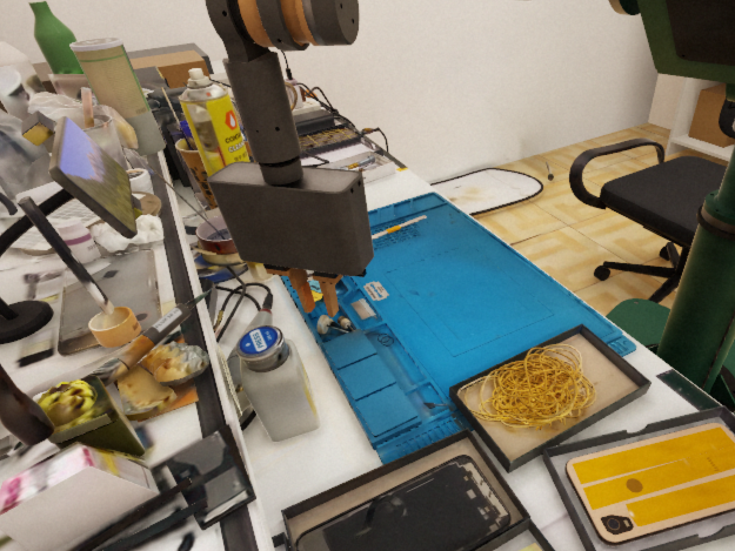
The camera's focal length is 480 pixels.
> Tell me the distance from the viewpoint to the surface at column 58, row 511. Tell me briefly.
28.5 centimeters.
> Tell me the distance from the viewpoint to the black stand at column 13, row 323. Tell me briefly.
48.3 centimeters.
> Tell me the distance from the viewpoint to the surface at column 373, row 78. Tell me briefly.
226.7 centimeters.
